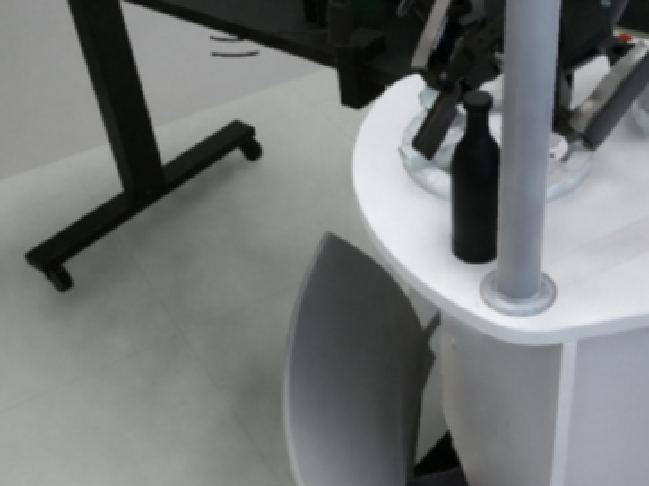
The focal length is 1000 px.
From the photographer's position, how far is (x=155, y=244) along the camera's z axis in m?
2.16

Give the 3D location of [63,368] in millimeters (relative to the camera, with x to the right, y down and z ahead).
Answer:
(-487, 235, 1888)

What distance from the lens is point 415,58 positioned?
605 mm

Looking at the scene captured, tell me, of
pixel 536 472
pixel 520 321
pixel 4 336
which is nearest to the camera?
pixel 520 321

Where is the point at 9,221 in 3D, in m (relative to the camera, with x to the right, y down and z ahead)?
(-0.709, -0.048, 2.286)

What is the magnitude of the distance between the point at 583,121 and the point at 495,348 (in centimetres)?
23.4

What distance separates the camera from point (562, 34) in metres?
0.56

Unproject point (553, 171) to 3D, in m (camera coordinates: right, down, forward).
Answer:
(0.149, -0.047, 0.647)

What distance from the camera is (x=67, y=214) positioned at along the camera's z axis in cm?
228.5

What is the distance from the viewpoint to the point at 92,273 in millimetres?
2105

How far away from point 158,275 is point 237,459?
541mm

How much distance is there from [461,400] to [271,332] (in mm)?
1030

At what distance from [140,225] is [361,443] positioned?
1.56 metres

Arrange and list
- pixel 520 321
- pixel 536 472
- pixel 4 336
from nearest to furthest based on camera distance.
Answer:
pixel 520 321 → pixel 536 472 → pixel 4 336

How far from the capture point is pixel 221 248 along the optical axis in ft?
6.97

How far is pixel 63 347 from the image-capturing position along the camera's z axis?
6.348 ft

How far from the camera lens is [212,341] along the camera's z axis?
6.237ft

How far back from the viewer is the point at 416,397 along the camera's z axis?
92.2 cm

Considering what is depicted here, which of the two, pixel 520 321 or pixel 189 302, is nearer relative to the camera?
pixel 520 321

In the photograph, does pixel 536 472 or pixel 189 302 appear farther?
pixel 189 302

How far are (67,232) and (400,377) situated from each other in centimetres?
136.9

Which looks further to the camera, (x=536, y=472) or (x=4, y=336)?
(x=4, y=336)

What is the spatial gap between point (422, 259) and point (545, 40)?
18.3cm
